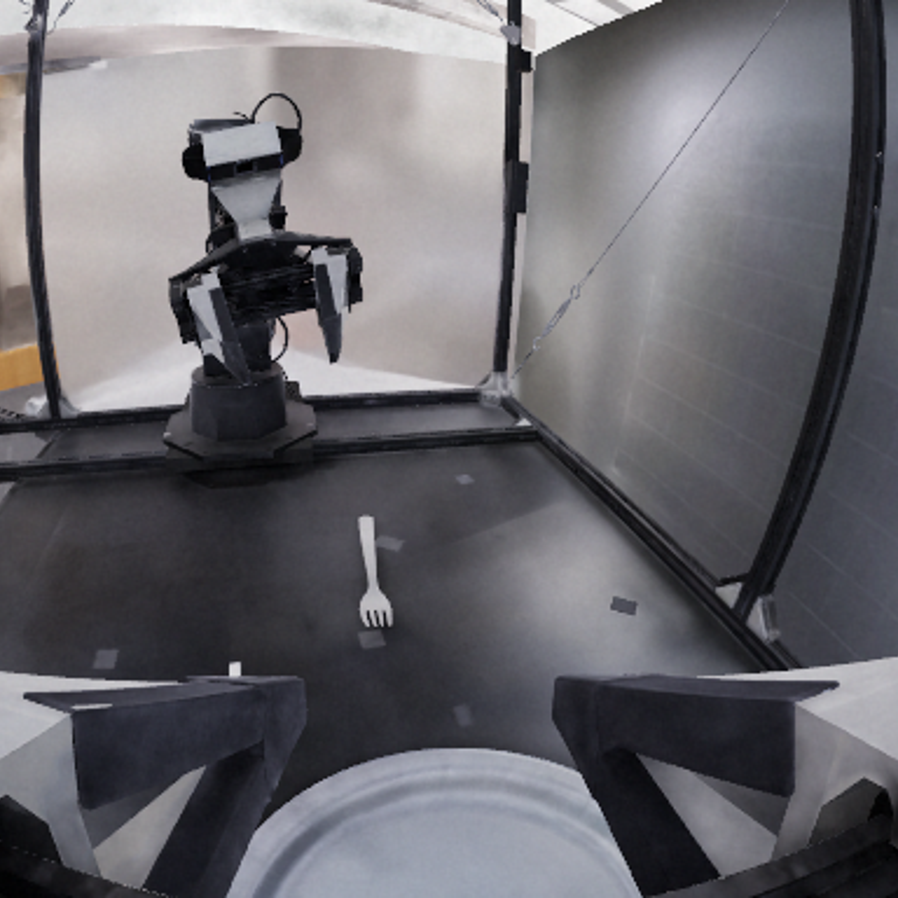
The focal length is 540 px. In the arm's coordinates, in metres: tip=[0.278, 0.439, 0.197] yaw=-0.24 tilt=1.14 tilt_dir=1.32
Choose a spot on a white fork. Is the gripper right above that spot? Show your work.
White fork: pixel (372, 604)
Where the gripper would land: below the picture
Error right in the picture: about -0.029 m
Error up in the picture: about 0.271 m
Picture right, in the arm's axes = (cos(yaw), sin(yaw)) = (cos(-0.24), sin(-0.24)) = (0.971, -0.238)
Picture up, in the arm's axes = (-sin(yaw), cos(yaw)) = (0.238, 0.971)
Move = error right * picture right + error up * picture up = -0.029 * (0.971, -0.238) + 0.271 * (0.238, 0.971) = (0.036, 0.270) m
Target = tip + move = (0.278, 0.439) + (0.036, 0.270) = (0.314, 0.709) m
Length of the move = sqrt(0.036^2 + 0.270^2) = 0.272 m
Lined up (within 0.02 m)? 0.272 >= 0.02, so no
